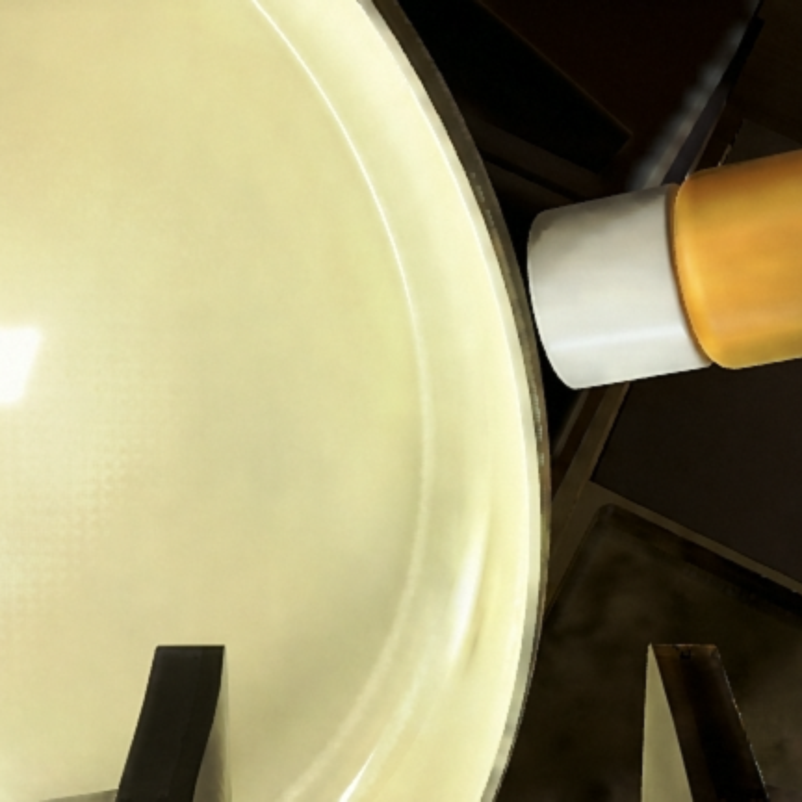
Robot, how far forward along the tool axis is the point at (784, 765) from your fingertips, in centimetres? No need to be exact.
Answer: 18
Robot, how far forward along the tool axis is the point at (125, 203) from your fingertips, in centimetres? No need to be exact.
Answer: 14
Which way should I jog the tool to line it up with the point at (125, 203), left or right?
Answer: left
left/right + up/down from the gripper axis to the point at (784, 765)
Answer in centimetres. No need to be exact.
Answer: right by 8 / down by 12
